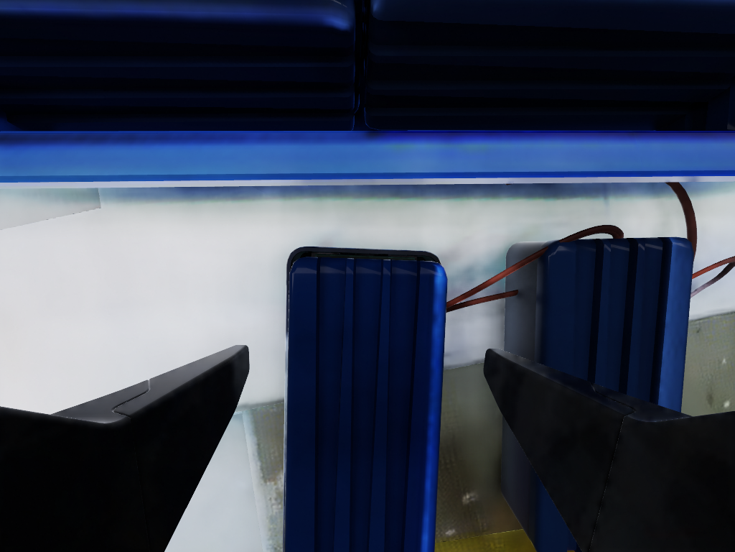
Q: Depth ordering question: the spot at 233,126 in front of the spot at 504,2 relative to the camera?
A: no
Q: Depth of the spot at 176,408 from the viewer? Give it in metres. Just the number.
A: 0.068
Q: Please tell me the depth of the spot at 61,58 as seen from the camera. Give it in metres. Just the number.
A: 0.100
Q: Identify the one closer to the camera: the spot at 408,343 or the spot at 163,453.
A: spot at 163,453
